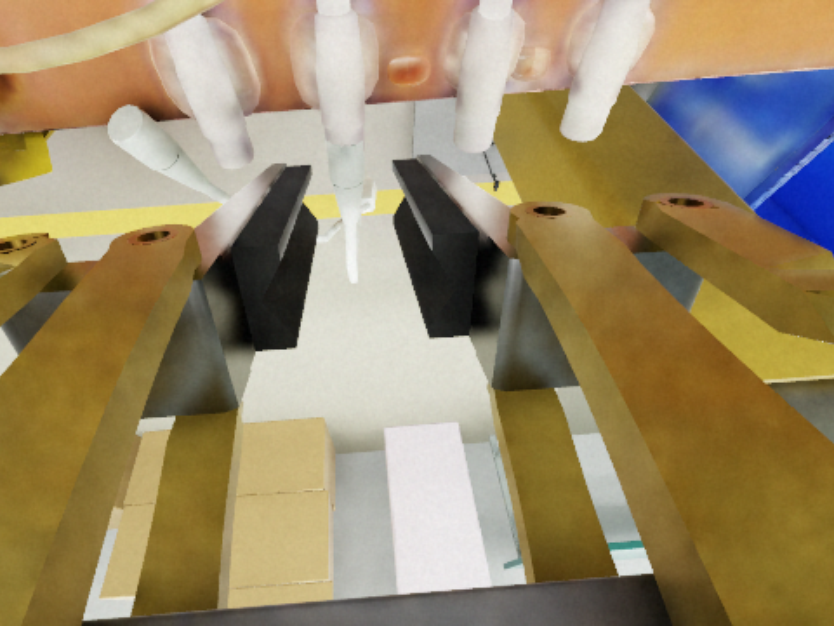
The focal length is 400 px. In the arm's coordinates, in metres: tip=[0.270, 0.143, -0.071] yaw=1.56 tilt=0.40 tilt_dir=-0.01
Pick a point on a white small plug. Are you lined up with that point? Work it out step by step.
White small plug: at (351, 167)
Where the gripper would land: (352, 179)
Offset right in the picture ~ -0.001 m
Offset up in the picture ~ 0.005 m
Picture right, in the arm's axes = (cos(yaw), sin(yaw)) = (cos(1.56), sin(1.56)) = (0.011, 1.000)
Picture up, in the arm's axes = (-sin(yaw), cos(yaw)) = (-1.000, 0.011)
Move = offset right * picture right + offset up * picture up = -0.001 * (0.011, 1.000) + 0.005 * (-1.000, 0.011) = (-0.005, -0.001) m
New position = tip + move = (0.270, 0.143) + (-0.005, -0.001) = (0.265, 0.142) m
Length of the move = sqrt((-0.005)**2 + (-0.001)**2) = 0.005 m
Lined up (within 0.02 m)? 0.005 < 0.02, so yes
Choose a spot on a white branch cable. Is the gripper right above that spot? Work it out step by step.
White branch cable: at (350, 240)
Where the gripper would land: (352, 179)
Offset right in the picture ~ -0.004 m
Offset up in the picture ~ -0.032 m
Picture right, in the arm's axes = (cos(yaw), sin(yaw)) = (cos(1.56), sin(1.56)) = (0.011, 1.000)
Picture up, in the arm's axes = (-sin(yaw), cos(yaw)) = (-1.000, 0.011)
Move = offset right * picture right + offset up * picture up = -0.004 * (0.011, 1.000) + (-0.032) * (-1.000, 0.011) = (0.032, -0.004) m
New position = tip + move = (0.270, 0.143) + (0.032, -0.004) = (0.302, 0.139) m
Length of the move = sqrt(0.032**2 + (-0.004)**2) = 0.032 m
Lined up (within 0.02 m)? 0.032 >= 0.02, so no
